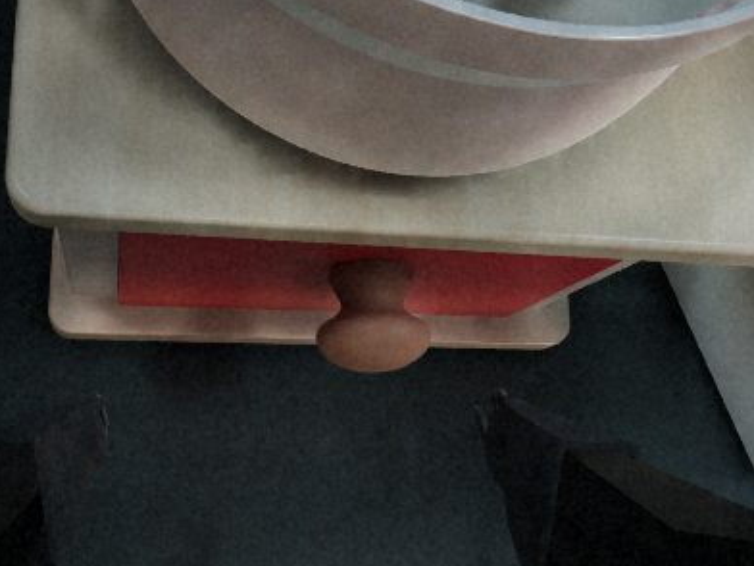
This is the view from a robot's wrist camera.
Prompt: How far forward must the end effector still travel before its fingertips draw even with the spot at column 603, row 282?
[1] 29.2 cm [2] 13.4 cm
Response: 2

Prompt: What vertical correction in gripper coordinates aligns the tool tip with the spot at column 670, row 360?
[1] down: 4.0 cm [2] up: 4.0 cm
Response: 1

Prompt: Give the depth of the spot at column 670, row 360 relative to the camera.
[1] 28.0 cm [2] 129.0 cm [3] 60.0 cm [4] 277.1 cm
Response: 1

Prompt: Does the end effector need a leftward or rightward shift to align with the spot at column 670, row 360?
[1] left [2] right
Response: 2

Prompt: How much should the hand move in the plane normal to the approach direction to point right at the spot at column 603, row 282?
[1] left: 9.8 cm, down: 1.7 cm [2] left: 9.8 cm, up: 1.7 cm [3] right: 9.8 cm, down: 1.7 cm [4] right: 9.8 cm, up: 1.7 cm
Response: 3

